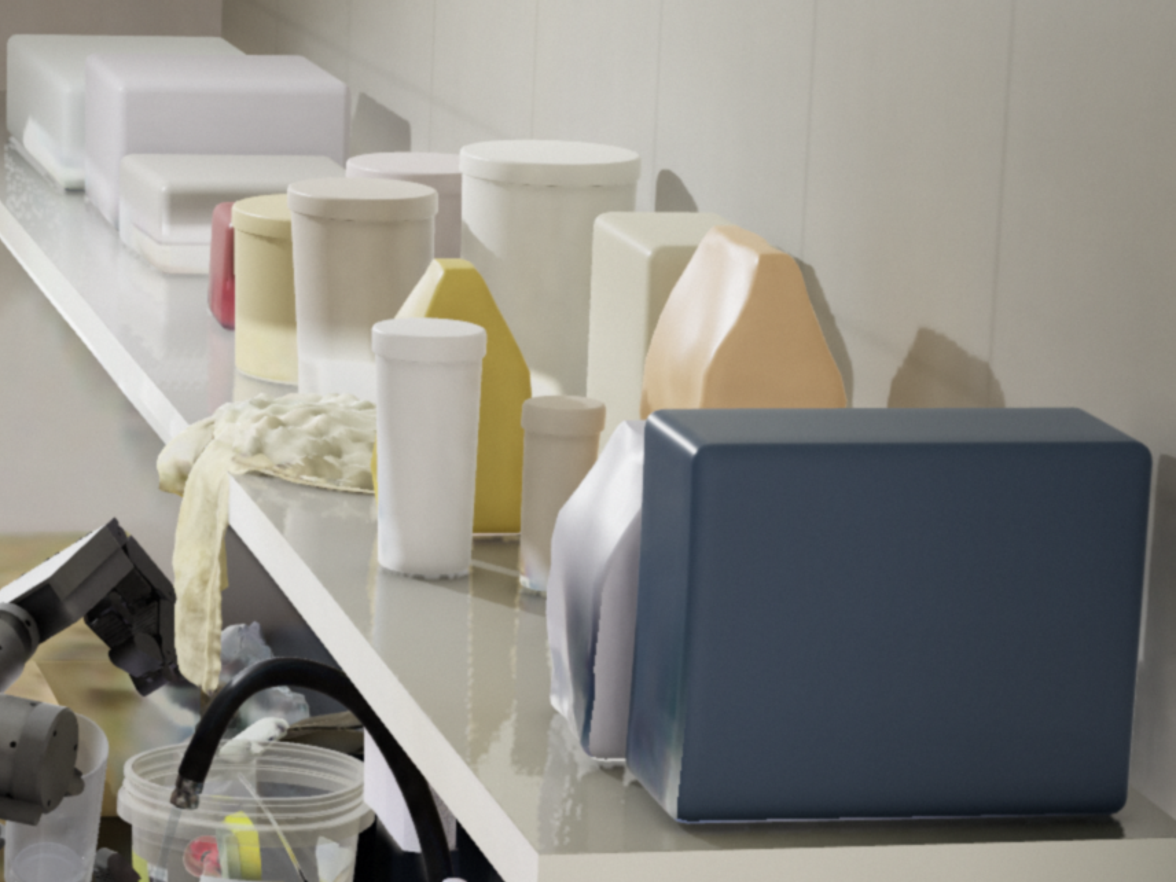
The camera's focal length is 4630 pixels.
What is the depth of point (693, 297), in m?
2.454
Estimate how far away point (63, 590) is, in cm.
293.0
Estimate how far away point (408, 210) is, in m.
2.885
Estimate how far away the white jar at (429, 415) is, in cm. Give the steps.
Real size ≈ 13.7 cm
Edges: (429, 318), (429, 573)
Size in the image = 573 - 318 = 255 px
Depth = focal length · real size / size in the image = 4630 · 13.7 / 255 = 248.7 cm
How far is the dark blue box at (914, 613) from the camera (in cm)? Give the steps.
Real size ≈ 22.3 cm
Edges: (636, 615), (1141, 613)
Size in the image = √((1141 - 636)² + (615 - 613)²) = 505 px
Depth = focal length · real size / size in the image = 4630 · 22.3 / 505 = 204.5 cm
